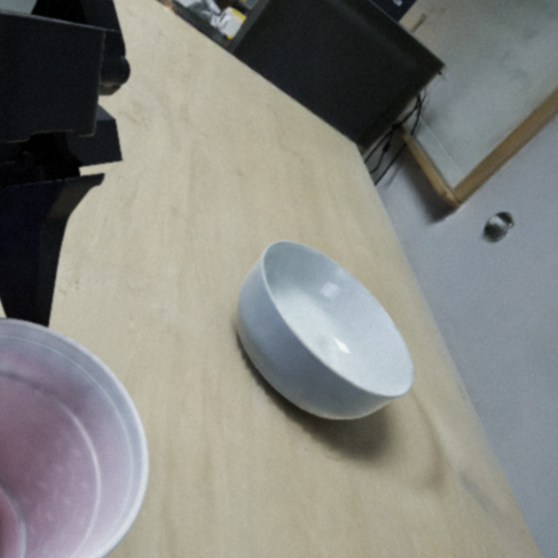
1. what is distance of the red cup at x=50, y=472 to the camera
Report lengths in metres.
~0.250 m
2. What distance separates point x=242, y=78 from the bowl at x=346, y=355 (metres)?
~0.722 m
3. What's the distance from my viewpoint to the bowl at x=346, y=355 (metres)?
~0.616 m
